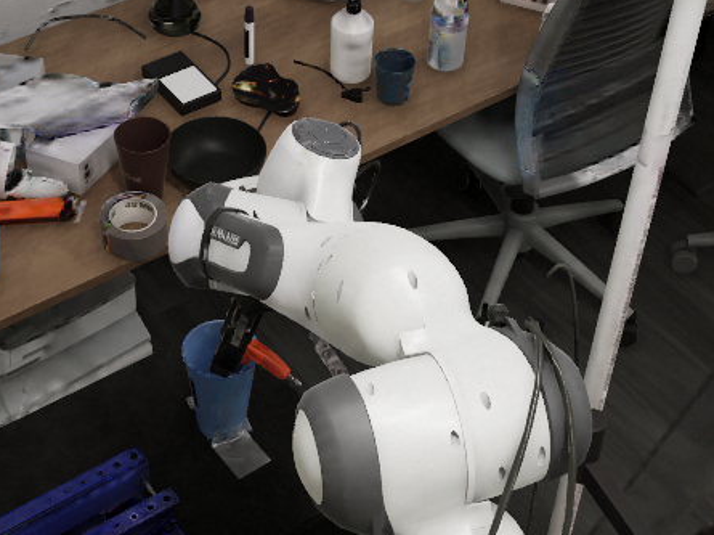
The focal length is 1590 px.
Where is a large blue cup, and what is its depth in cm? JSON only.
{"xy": [235, 441], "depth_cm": 192.3}
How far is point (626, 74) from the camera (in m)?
2.927
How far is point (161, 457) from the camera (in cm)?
190.4
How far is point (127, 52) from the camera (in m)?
2.904
